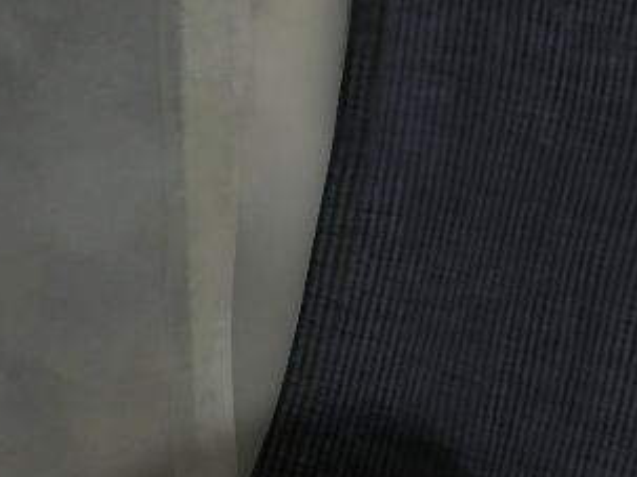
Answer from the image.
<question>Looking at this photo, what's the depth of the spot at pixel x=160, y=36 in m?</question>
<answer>0.42 m.</answer>
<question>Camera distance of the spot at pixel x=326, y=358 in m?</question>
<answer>Its depth is about 0.41 m.</answer>
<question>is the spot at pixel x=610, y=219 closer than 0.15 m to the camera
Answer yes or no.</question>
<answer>No.</answer>
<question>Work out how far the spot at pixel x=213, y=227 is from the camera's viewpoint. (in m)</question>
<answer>Looks like 0.42 m.</answer>
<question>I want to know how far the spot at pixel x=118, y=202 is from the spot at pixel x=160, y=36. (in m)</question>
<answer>Close to 0.06 m.</answer>
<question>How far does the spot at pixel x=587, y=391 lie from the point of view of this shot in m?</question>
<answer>Looks like 0.37 m.</answer>
